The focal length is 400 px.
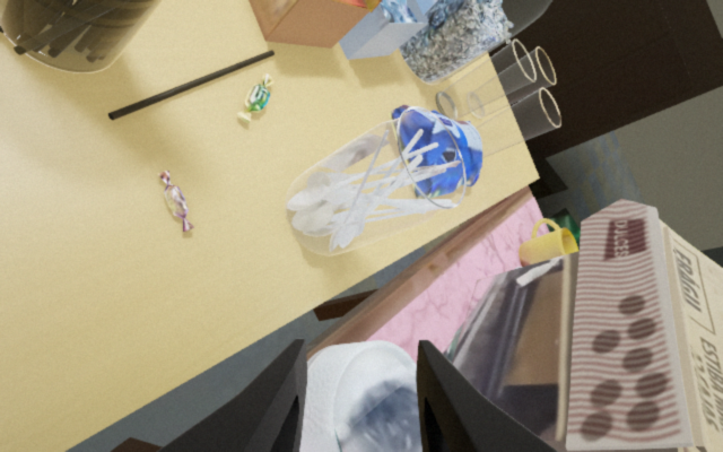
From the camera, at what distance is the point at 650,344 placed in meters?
0.298

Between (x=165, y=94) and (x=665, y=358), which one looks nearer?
(x=665, y=358)

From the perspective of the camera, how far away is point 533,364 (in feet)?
1.247

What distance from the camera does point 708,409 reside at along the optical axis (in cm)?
28.0

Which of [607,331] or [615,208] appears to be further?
[615,208]

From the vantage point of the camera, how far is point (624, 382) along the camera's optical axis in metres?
0.291

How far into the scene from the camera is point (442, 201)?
327mm

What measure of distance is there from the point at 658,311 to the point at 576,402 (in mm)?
97

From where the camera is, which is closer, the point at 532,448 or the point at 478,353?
the point at 532,448

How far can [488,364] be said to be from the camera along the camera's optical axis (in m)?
0.419

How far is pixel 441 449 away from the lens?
0.303 ft

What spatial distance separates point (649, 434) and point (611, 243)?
188 millimetres

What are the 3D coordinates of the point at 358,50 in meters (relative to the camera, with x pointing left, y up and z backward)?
(0.004, 0.232, -0.525)

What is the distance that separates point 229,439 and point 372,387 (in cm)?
28.5

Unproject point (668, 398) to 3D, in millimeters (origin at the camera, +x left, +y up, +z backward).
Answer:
(-203, -114, -263)

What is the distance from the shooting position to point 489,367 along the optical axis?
1.360 feet

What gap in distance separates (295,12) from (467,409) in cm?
43.9
